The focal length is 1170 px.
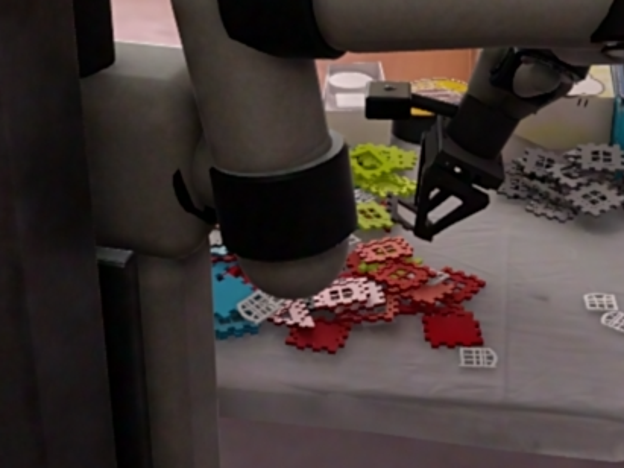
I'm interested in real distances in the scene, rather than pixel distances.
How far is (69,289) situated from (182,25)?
17.8cm

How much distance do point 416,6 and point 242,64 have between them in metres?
0.122

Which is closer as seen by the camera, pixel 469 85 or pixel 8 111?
pixel 8 111

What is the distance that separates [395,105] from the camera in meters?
1.037

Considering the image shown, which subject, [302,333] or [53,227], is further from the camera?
[302,333]

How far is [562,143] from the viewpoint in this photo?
1.382m

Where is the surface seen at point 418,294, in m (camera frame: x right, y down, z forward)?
(0.101, 0.057, 1.110)

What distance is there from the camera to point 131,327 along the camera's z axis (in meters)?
0.816

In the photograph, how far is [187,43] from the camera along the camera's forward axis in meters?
0.734

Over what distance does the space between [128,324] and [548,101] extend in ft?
1.373

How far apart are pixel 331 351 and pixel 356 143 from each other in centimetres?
45.9

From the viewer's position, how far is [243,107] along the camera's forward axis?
73.4 centimetres

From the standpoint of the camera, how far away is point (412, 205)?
1134 millimetres

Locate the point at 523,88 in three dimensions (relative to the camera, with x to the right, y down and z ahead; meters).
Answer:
(0.176, -0.121, 0.965)

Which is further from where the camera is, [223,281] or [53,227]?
[223,281]

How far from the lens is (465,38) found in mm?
669

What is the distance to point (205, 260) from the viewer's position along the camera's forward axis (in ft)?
2.856

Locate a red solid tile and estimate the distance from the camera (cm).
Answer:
[334, 332], 107.5 cm
